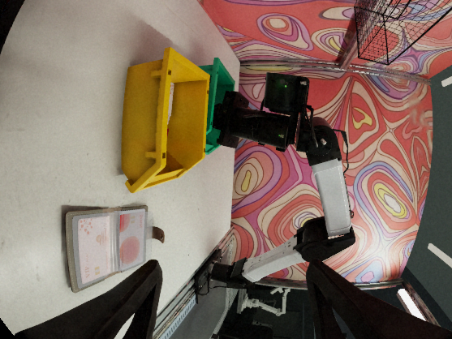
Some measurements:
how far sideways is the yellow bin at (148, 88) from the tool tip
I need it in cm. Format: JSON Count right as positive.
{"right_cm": -10.4}
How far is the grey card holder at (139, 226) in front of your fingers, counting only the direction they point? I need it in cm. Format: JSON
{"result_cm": 14.6}
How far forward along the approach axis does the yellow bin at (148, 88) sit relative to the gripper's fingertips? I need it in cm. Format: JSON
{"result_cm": 16.9}
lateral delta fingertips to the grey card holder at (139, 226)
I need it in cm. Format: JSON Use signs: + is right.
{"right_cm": -13.9}
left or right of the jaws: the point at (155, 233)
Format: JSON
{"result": "left"}
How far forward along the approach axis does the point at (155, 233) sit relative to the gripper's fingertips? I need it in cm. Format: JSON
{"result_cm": 18.5}
